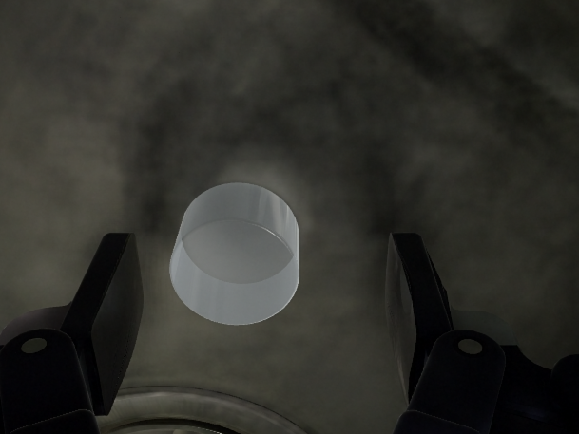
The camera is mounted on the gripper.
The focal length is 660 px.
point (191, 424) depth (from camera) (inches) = 8
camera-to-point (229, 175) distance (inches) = 6
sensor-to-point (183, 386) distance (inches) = 7
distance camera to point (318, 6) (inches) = 5
